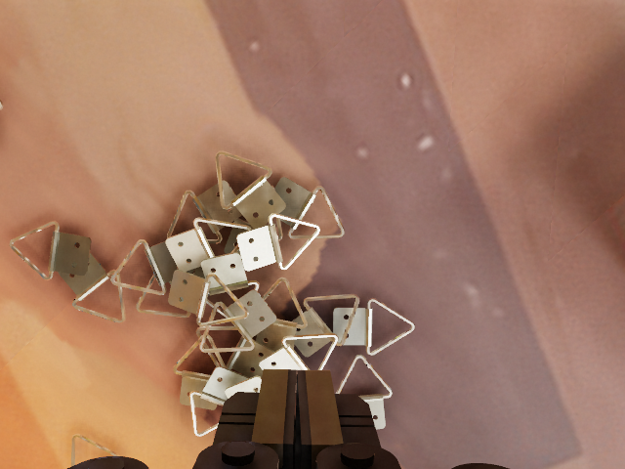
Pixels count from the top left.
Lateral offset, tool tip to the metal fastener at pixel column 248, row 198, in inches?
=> left: 0.7 inches
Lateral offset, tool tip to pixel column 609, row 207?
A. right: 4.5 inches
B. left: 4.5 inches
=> A.
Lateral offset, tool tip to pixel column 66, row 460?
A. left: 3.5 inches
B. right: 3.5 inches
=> A.
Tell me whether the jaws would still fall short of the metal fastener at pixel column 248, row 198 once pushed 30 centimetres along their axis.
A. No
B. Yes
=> A.
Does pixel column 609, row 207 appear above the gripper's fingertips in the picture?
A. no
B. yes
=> B.
